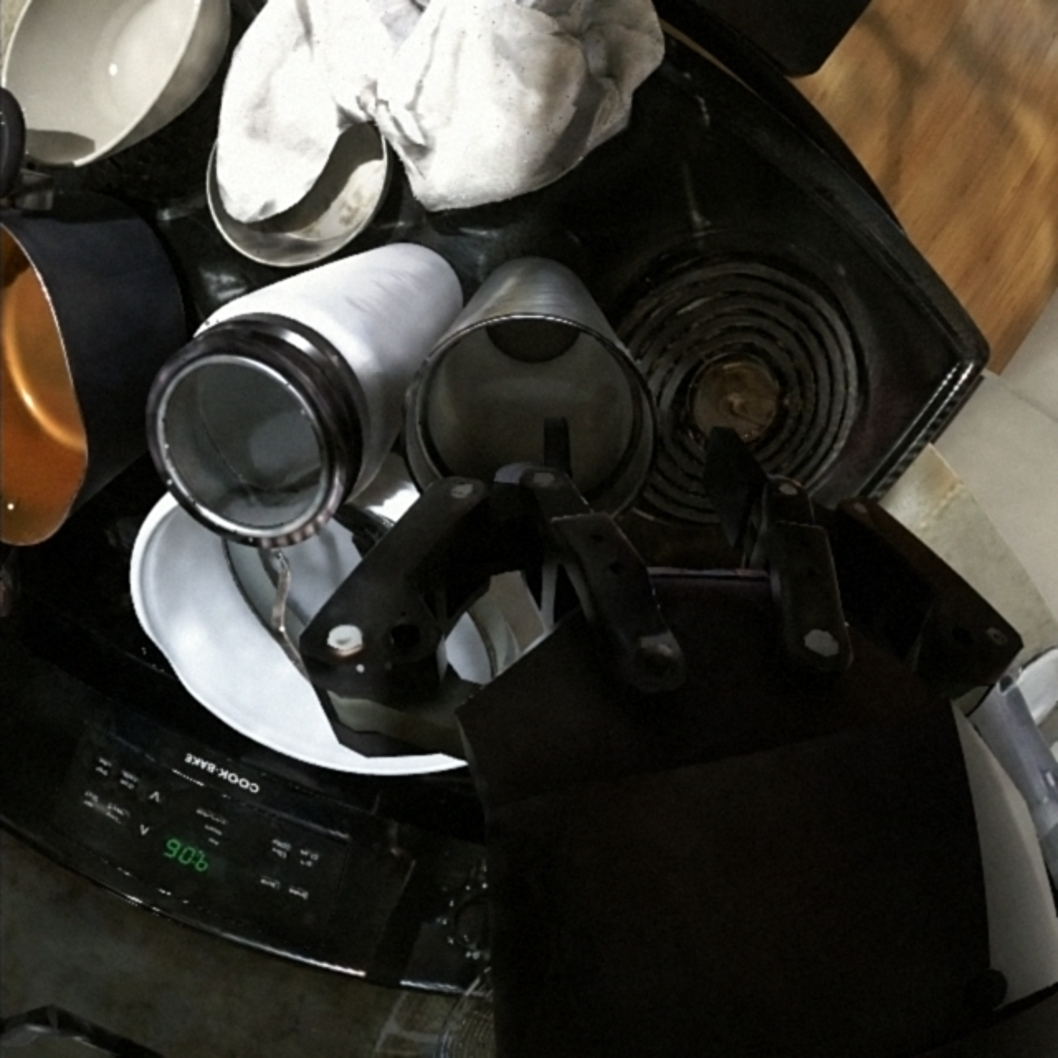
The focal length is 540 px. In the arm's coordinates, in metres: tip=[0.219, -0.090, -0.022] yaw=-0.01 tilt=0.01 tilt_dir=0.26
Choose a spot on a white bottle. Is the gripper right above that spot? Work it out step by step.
White bottle: at (276, 465)
Going straight down, the gripper lands at: (631, 434)
Offset right in the picture ≈ -0.129 m
Offset up in the picture ≈ -0.015 m
Picture right, in the arm's axes = (cos(yaw), sin(yaw)) = (cos(-0.01), sin(-0.01)) = (1.000, -0.010)
Picture up, in the arm's axes = (-sin(yaw), cos(yaw)) = (0.010, 1.000)
Move = offset right × picture right + offset up × picture up = -0.129 × (1.000, -0.010) + (-0.015) × (0.010, 1.000) = (-0.129, -0.014) m
Target = tip + move = (0.219, -0.090) + (-0.129, -0.014) = (0.090, -0.104) m
Length of the move = √((-0.129)² + (-0.014)²) = 0.130 m
Lined up (within 0.02 m)? 0.130 ≥ 0.02, so no
